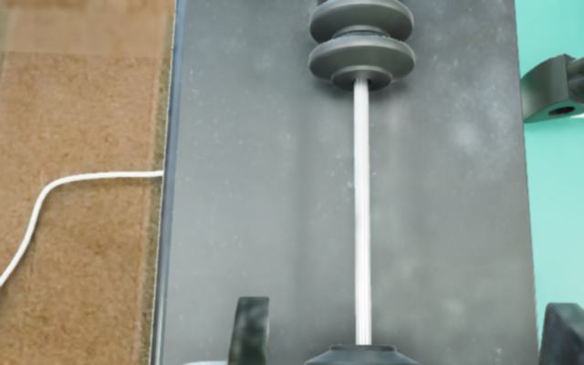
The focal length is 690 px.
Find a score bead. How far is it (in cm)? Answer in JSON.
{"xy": [353, 59], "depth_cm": 19.6}
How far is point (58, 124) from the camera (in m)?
1.115
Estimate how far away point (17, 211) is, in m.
1.075
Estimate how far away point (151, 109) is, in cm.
112.7
